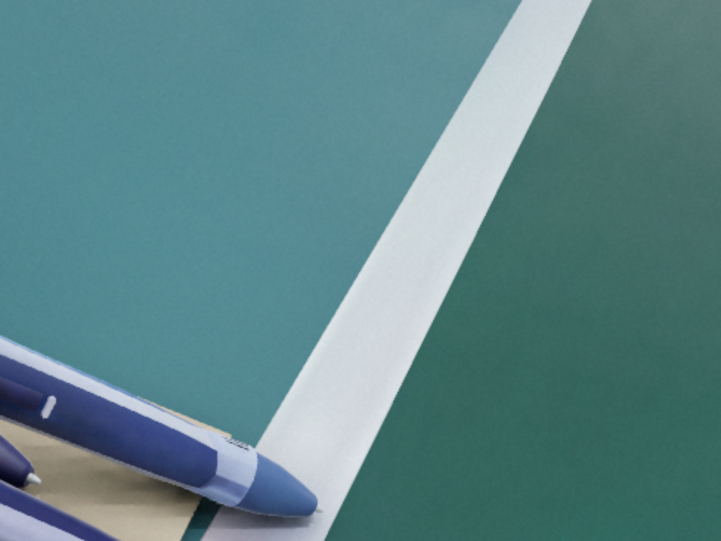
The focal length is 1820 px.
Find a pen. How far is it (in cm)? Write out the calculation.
Location: (243, 481)
Endpoints: (31, 430), (63, 363)
Apparent size = √((63 − 31)² + (430 − 363)²) = 74 px
Real size ≈ 2.4 cm
Depth = focal length × real size ÷ apparent size = 1820 × 2.4 ÷ 74 = 59.0 cm
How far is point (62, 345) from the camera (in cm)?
64.2
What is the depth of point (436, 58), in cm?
93.8
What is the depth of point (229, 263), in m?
0.719
